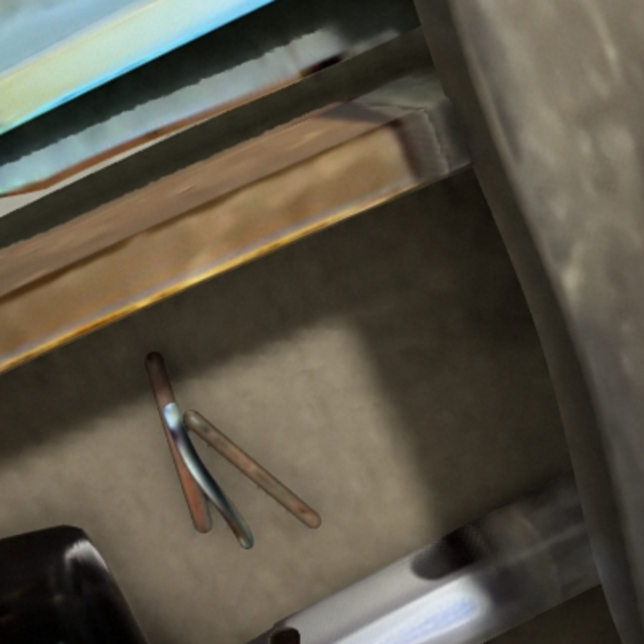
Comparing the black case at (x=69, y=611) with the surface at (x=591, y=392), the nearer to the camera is the surface at (x=591, y=392).
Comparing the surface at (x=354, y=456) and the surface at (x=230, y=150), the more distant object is the surface at (x=354, y=456).
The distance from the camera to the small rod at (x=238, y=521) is 10.9 inches.
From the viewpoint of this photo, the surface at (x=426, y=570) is 11.1 inches away.
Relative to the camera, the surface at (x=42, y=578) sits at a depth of 10.1 inches.
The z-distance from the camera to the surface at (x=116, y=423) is 10.5 inches.
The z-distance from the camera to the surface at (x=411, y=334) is 10.6 inches.
